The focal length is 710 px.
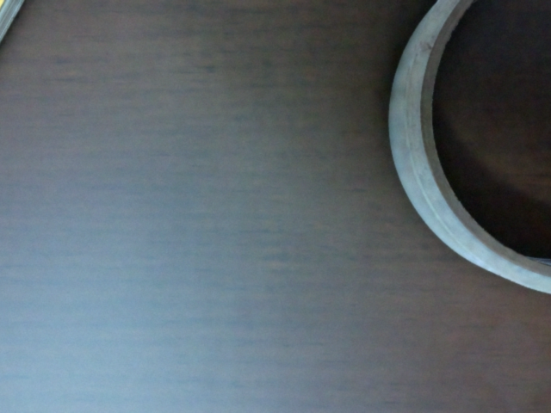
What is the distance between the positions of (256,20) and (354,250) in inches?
2.69

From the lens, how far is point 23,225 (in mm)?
196

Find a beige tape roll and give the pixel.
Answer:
(413,82)

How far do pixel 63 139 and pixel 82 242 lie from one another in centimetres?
2.9

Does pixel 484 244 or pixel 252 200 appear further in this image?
pixel 252 200

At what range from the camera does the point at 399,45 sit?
19.3 cm

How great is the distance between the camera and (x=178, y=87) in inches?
7.64

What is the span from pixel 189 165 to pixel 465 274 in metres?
0.081

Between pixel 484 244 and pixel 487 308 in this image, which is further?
pixel 487 308

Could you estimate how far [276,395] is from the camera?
197 millimetres

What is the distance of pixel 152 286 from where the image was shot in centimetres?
19.6

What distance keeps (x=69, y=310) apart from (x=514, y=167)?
0.421 feet

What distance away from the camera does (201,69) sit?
19.4cm

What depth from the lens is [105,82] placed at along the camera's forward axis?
0.637 feet

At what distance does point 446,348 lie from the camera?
19.6 cm

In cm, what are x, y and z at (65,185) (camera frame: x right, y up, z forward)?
(-5.8, 0.6, 19.5)

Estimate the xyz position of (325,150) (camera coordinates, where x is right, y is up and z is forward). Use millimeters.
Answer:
(14, 15, 194)
